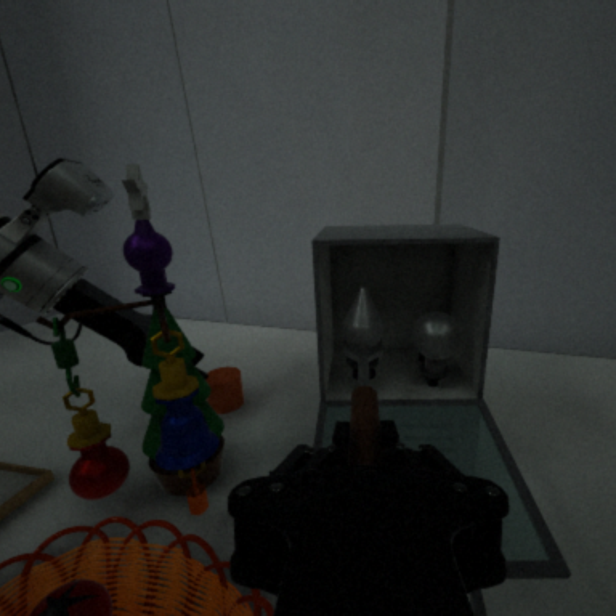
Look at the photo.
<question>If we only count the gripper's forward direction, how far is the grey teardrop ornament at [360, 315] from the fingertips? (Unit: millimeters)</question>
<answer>Approx. 92 mm.</answer>
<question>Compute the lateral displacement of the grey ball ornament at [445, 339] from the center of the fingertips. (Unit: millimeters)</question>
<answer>64 mm right.</answer>
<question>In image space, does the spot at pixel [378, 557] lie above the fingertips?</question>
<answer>No.</answer>
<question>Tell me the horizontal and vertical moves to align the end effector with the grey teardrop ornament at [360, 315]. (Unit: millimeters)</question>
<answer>2 mm left and 53 mm up.</answer>
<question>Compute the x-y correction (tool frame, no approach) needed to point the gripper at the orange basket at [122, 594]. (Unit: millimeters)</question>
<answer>149 mm left and 113 mm down.</answer>
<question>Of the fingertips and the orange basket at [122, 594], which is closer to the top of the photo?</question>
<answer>The fingertips.</answer>
